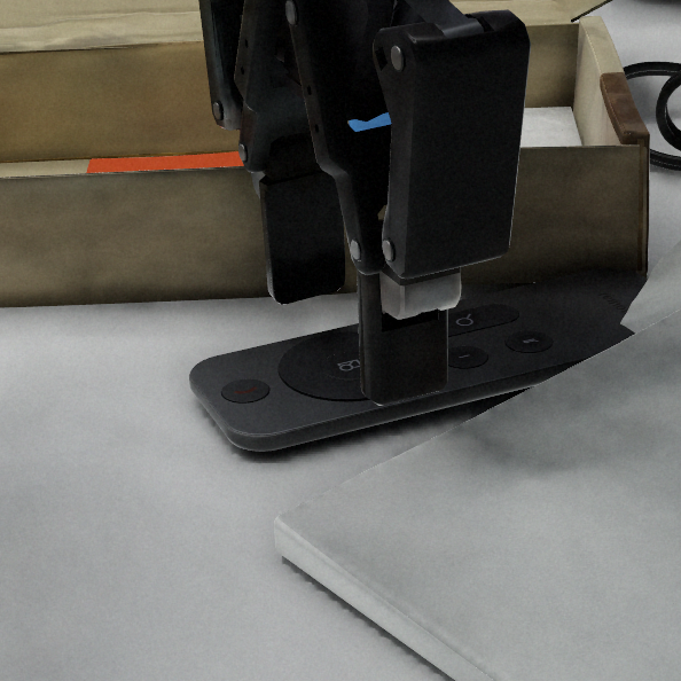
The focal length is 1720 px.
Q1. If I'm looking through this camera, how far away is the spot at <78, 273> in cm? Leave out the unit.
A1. 52.3

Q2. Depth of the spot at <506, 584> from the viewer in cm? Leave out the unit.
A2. 37.0

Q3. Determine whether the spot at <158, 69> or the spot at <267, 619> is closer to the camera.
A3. spot at <267, 619>

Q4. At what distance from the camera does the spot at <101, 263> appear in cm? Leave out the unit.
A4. 52.1

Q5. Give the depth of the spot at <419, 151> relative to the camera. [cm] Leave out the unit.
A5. 36.9

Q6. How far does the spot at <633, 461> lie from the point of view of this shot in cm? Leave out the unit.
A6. 41.3

